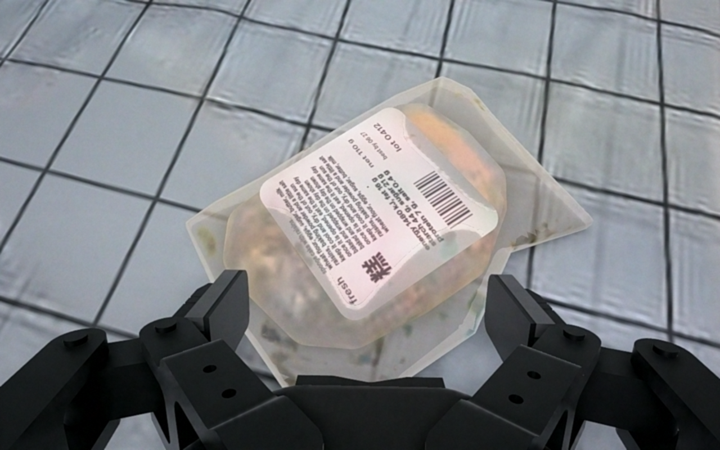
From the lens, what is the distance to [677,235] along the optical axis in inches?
7.10

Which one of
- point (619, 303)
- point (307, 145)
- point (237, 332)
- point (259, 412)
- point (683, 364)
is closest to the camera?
point (259, 412)

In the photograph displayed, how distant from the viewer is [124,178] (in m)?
0.193

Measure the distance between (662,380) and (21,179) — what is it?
0.824 ft

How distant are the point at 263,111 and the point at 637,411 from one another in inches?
7.34

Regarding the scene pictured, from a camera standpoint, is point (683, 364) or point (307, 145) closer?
point (683, 364)

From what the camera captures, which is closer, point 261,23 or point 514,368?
point 514,368

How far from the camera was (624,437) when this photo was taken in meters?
0.100

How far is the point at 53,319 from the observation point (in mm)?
169

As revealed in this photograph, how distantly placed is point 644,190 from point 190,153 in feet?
0.692

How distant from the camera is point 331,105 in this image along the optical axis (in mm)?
208

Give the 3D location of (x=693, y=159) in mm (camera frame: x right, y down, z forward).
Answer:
(156, -31, 194)

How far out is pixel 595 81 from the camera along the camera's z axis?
21.2 centimetres

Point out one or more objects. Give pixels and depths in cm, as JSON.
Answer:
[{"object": "clear food bag", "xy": [410, 239], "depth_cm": 14.8}]

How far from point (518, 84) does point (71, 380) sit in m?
0.215

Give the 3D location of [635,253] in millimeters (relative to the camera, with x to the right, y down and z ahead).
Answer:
(118, 12, 177)

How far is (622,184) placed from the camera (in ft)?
0.623

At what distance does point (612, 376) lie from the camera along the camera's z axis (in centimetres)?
9.6
